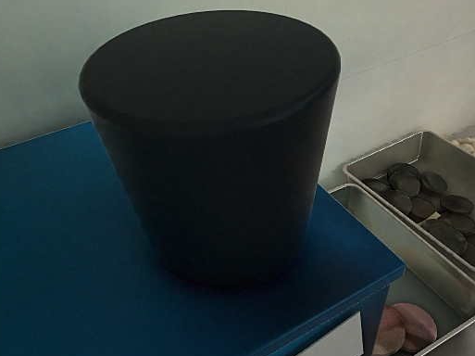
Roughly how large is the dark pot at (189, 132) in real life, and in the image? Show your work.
Actual size ≈ 16.3 cm
Edge pixels: (181, 14), (294, 257)
Apparent size = √((294 − 181)² + (257 − 14)²) = 268 px
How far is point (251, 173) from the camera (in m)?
0.194
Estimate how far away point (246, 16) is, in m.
0.262
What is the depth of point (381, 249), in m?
0.280
